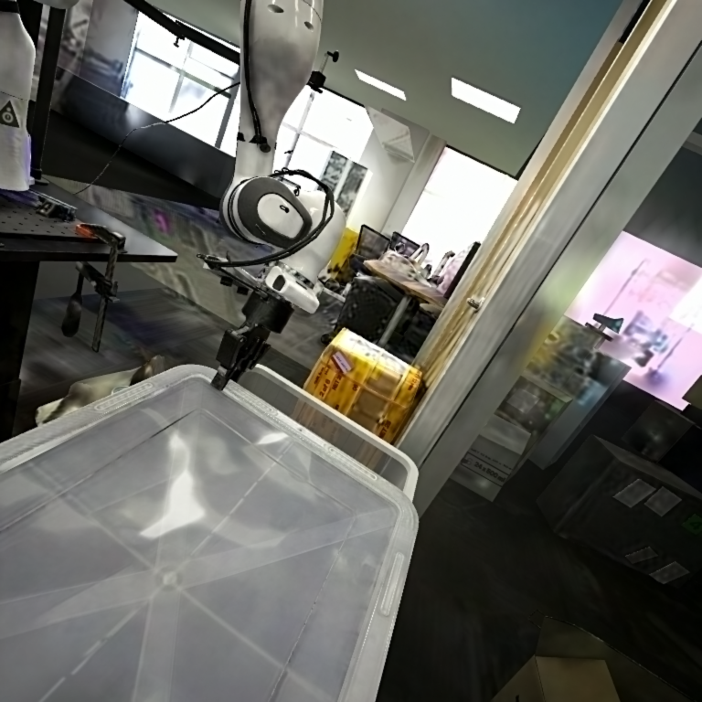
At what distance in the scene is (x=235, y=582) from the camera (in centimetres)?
39.2

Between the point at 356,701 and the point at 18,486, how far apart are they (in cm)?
37.9

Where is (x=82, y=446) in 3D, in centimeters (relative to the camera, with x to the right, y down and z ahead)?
(-31.0, 11.0, 43.6)

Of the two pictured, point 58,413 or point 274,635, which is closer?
point 274,635

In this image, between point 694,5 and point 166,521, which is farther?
point 694,5

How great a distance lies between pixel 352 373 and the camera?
170.6cm

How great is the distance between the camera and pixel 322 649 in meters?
0.37

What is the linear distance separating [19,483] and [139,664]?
0.21 m

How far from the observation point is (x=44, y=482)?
0.39 m

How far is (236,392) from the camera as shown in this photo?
2.024 ft

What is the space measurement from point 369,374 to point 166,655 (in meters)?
1.40

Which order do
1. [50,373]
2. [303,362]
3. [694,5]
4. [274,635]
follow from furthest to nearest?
1. [303,362]
2. [50,373]
3. [694,5]
4. [274,635]

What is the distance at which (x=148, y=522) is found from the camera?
40.3 centimetres

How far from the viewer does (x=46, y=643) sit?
29.4cm

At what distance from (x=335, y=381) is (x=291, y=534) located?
4.158 feet

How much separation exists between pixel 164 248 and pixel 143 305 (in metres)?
1.55

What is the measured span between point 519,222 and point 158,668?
173.8cm

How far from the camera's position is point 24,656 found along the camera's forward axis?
0.929ft

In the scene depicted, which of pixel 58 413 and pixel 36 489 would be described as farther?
pixel 58 413

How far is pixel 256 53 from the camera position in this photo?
0.50m

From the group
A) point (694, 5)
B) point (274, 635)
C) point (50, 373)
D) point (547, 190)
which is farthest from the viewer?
point (547, 190)

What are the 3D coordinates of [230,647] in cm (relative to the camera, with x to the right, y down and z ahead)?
(-11.0, 27.0, 34.4)

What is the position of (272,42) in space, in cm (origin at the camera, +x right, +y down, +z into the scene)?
(-10.2, -40.1, 49.0)
